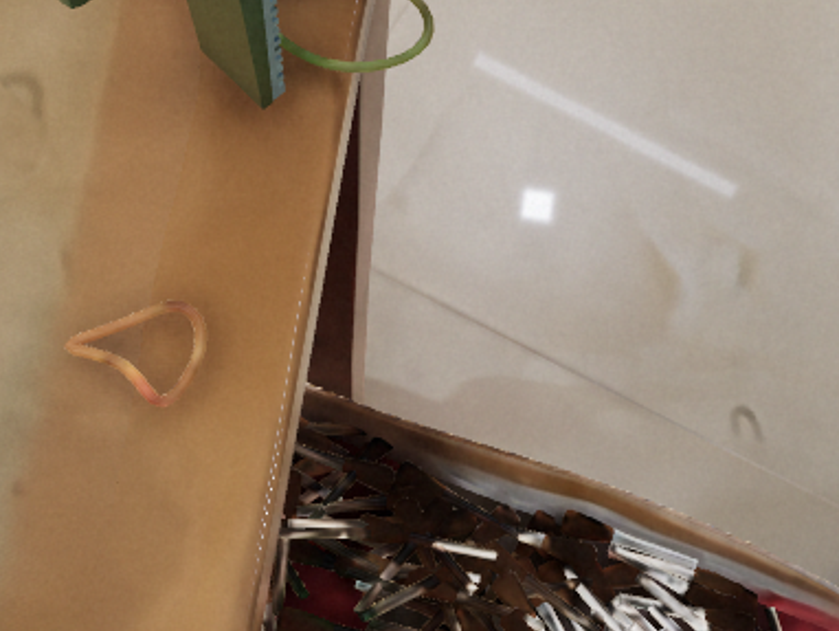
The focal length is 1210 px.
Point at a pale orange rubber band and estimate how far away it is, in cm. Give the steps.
Location: (185, 381)
Opposite edges: (122, 373), (167, 301)
Span in the image = √((167 - 122)² + (373 - 301)²) = 85 px
Actual span ≈ 2.0 cm
Distance from the camera = focal length · actual span / span in the image = 1210 · 2.0 / 85 = 28.5 cm
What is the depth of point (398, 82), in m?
1.176
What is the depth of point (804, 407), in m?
1.097
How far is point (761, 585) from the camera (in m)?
0.495
